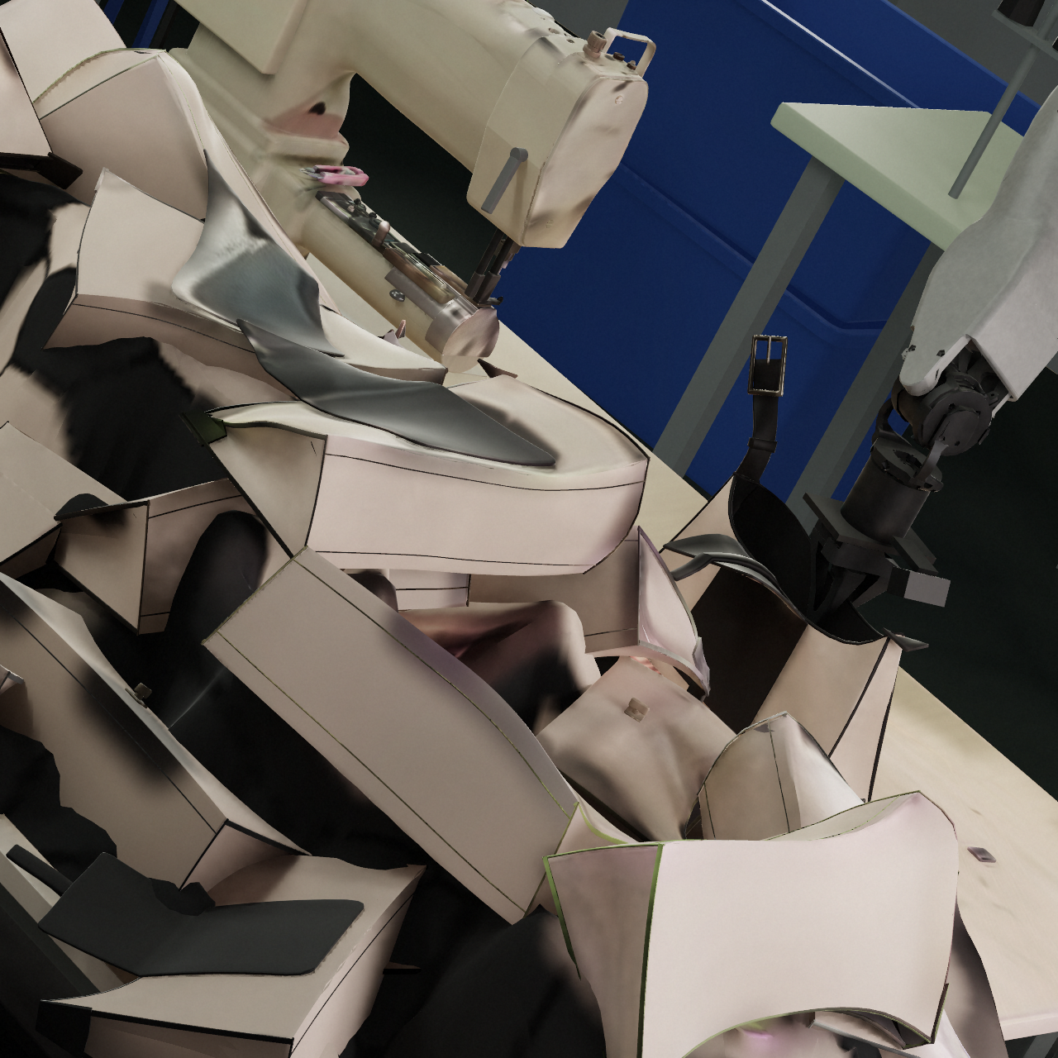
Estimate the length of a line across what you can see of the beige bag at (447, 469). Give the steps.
Physical size ≈ 32.9 cm
Edge pixels: (186, 426), (641, 502)
Apparent size = √((641 − 186)² + (502 − 426)²) = 461 px
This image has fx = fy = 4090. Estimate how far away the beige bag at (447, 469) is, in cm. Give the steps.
Depth = focal length × physical size ÷ apparent size = 4090 × 32.9 ÷ 461 = 291.9 cm
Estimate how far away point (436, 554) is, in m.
2.841
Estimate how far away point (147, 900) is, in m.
2.630
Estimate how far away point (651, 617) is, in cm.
301.5
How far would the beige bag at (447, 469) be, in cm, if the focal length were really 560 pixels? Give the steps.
Depth = focal length × physical size ÷ apparent size = 560 × 32.9 ÷ 461 = 40.0 cm
